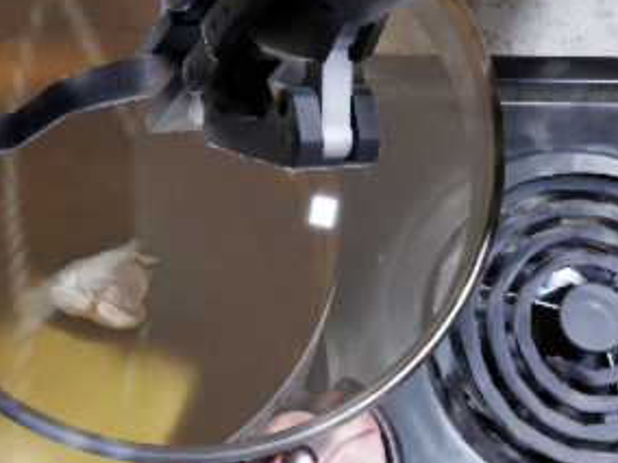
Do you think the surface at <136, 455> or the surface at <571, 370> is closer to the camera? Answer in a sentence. I'd say the surface at <136, 455>.
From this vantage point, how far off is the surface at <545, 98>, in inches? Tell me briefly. Roughly 30.0 inches from the viewpoint.
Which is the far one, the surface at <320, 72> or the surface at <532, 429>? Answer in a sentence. The surface at <532, 429> sits farther back.
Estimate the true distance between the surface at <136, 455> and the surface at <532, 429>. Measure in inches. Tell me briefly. Somewhere around 10.5 inches.
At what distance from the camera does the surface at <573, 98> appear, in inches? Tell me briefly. Around 30.1 inches.
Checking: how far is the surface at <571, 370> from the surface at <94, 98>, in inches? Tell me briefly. 12.8 inches
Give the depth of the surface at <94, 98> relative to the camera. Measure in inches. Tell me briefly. Close to 19.0 inches.
